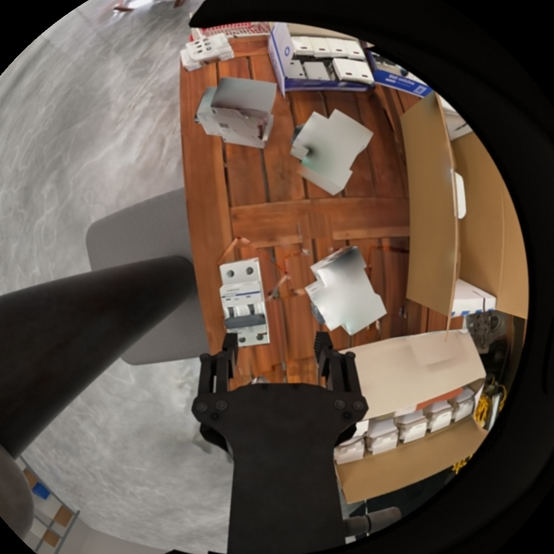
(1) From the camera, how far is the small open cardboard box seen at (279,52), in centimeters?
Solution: About 20.2 cm
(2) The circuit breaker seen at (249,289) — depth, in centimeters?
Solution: About 22.1 cm
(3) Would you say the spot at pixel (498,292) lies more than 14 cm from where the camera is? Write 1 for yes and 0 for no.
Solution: 1
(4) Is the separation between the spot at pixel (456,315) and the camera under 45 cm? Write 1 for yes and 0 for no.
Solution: 1
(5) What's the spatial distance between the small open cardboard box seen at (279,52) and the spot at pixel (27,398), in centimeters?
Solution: About 42.1 cm
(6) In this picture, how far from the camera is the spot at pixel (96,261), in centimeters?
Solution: About 56.5 cm
